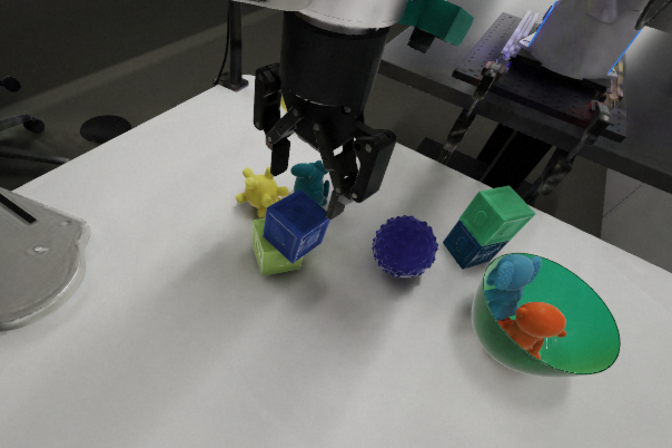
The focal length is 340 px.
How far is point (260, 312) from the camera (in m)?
0.42
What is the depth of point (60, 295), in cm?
38.6
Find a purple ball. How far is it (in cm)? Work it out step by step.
Location: (398, 250)
Edges: (372, 246), (437, 246)
Apparent size = 437 − 372 = 65 px
True size ≈ 8.0 cm
Distance from the camera = focal length × true size ÷ apparent size = 340 × 8.0 ÷ 65 = 41.8 cm
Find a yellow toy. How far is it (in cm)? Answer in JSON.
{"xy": [269, 193], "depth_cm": 49.2}
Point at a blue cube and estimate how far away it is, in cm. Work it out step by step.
Location: (302, 224)
Edges: (273, 246), (316, 202)
Apparent size = √((316 − 273)² + (246 − 202)²) = 62 px
True size ≈ 7.3 cm
Distance from the camera = focal length × true size ÷ apparent size = 340 × 7.3 ÷ 62 = 40.0 cm
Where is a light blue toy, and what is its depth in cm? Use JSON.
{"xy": [517, 272], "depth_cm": 39.5}
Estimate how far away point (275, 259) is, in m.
0.43
